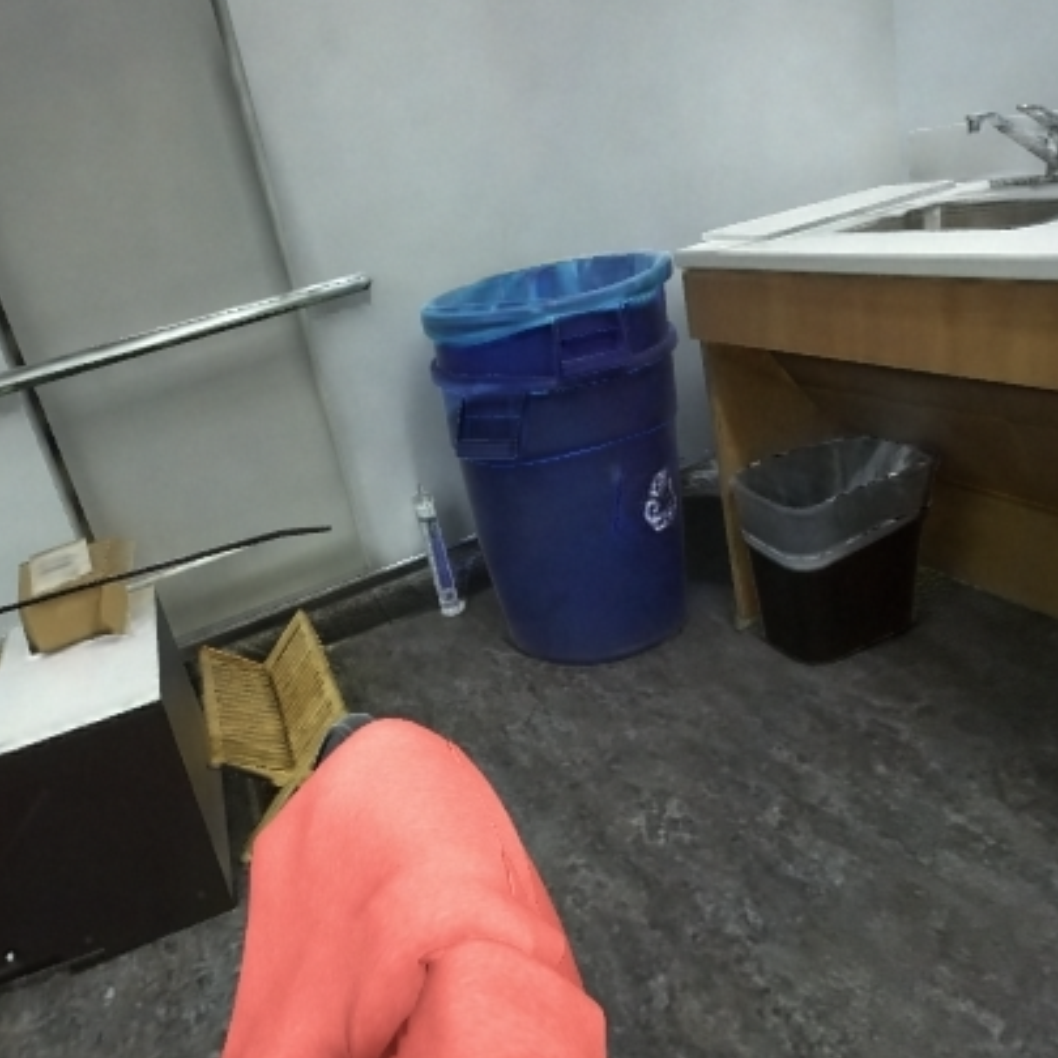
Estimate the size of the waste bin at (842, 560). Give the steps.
Actual size: about 42.9 cm
Edges: (827, 442), (875, 639)
Apparent size = sqrt((875 - 827)^2 + (639 - 442)^2) = 203 px
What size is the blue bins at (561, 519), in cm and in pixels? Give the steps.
Actual size: about 100.1 cm
Edges: (544, 261), (572, 665)
Apparent size = sqrt((572 - 544)^2 + (665 - 261)^2) = 405 px
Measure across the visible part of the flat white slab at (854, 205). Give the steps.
Actual size: about 48.9 cm
Edges: (722, 240), (952, 180)
Apparent size = sqrt((952 - 722)^2 + (240 - 180)^2) = 238 px
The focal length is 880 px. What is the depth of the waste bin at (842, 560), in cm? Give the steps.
Depth = focal length * actual size / apparent size = 880 * 42.9 / 203 = 186.0 cm
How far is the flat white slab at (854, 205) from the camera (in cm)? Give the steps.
Depth = focal length * actual size / apparent size = 880 * 48.9 / 238 = 180.8 cm
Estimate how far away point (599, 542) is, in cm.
188.8
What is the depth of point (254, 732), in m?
1.770
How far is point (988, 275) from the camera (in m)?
1.158
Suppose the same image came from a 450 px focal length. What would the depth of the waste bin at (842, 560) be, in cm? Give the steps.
Depth = focal length * actual size / apparent size = 450 * 42.9 / 203 = 95.1 cm
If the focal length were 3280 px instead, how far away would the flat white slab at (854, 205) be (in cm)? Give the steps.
Depth = focal length * actual size / apparent size = 3280 * 48.9 / 238 = 673.9 cm
